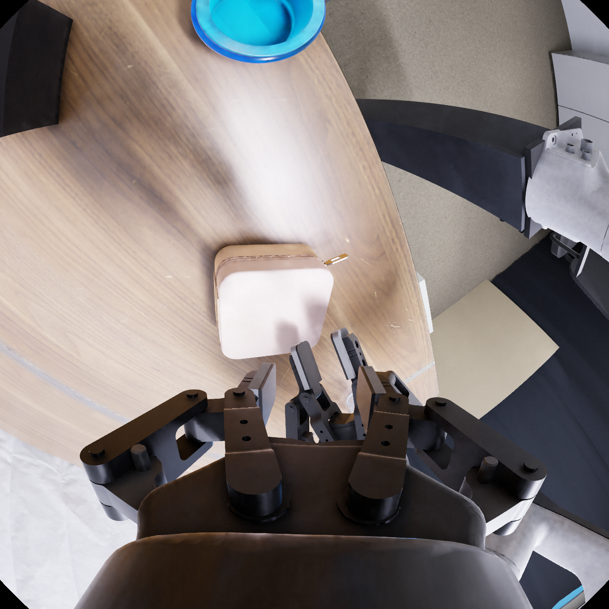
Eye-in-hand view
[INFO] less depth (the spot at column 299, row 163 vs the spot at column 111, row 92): the spot at column 111, row 92
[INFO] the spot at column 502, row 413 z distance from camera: 1.38 meters
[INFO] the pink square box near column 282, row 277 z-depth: 0.22 meters
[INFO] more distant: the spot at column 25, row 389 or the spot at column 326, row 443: the spot at column 25, row 389
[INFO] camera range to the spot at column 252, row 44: 0.14 meters
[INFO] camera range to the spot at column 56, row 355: 0.24 meters
